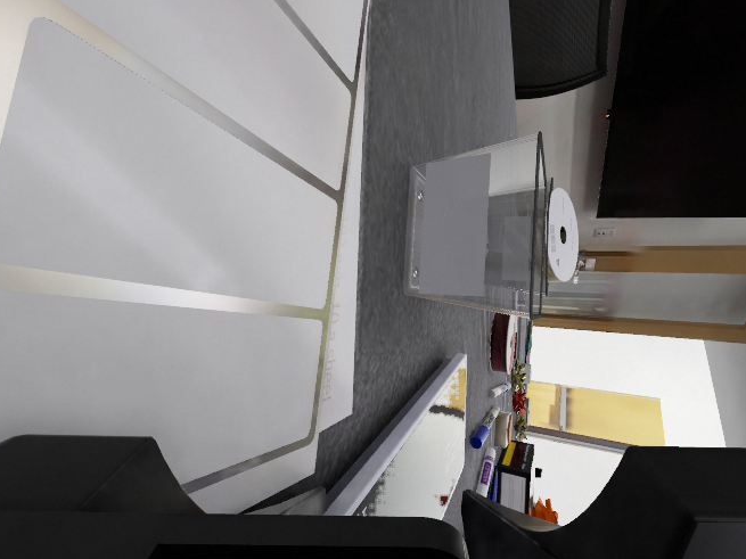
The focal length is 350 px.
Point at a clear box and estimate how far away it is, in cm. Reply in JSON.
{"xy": [476, 218], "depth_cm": 19.6}
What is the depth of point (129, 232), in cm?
7.9
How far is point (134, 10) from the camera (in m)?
0.078
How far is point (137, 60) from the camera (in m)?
0.079
